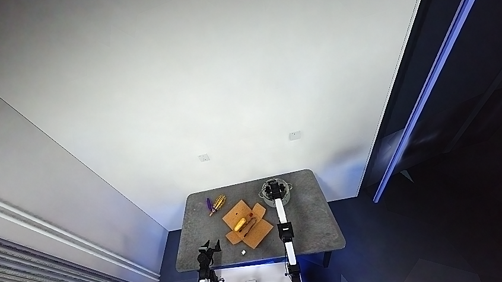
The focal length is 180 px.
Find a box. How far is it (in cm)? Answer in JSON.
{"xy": [234, 220], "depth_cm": 166.2}
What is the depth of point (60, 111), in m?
1.304
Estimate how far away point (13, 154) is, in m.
1.214
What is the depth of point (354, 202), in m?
2.237
